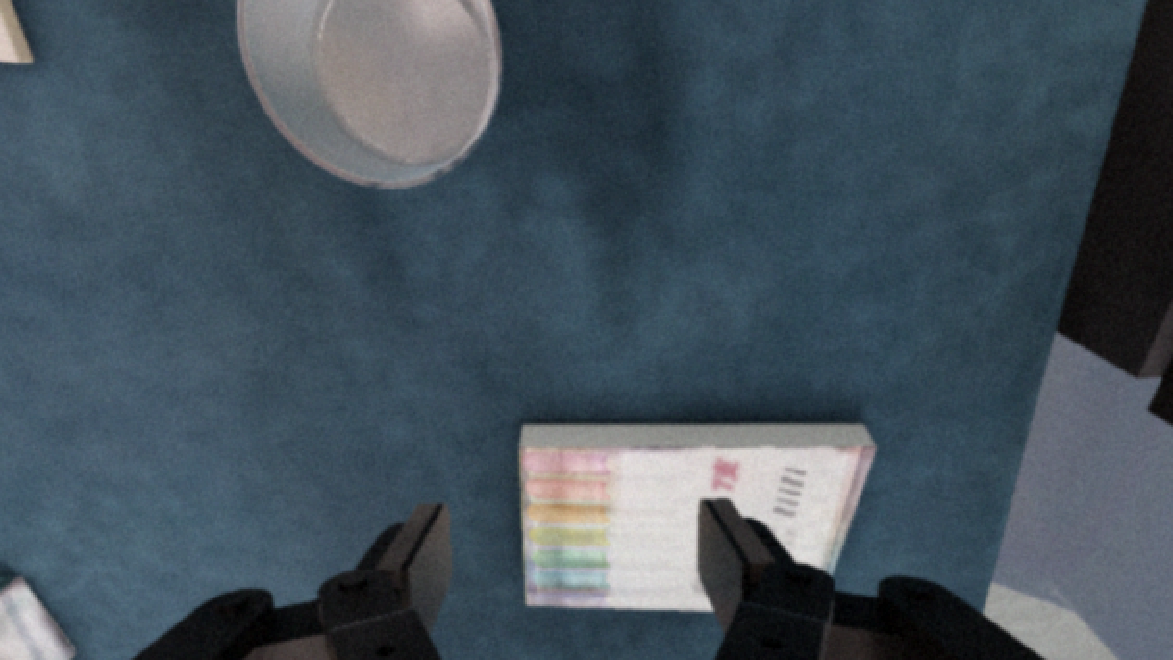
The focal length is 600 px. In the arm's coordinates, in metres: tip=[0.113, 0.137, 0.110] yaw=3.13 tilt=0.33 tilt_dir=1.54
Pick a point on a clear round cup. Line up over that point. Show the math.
Clear round cup: pixel (375, 81)
Spot straight below the gripper: (572, 374)
Offset right in the image ≈ -0.058 m
Offset up in the image ≈ 0.100 m
Image right, in the arm's axes = (cos(yaw), sin(yaw)) = (cos(3.13), sin(3.13)) = (-1.000, 0.012)
Image up, in the arm's axes = (-sin(yaw), cos(yaw)) = (-0.012, -1.000)
Move = offset right * image right + offset up * image up = -0.058 * (-1.000, 0.012) + 0.100 * (-0.012, -1.000) = (0.057, -0.101) m
Target = tip + move = (0.113, 0.137) + (0.057, -0.101) = (0.170, 0.036) m
Length of the move = sqrt(0.057^2 + (-0.101)^2) = 0.116 m
Lined up before the move (within 0.02 m)? 0.116 >= 0.02, so no
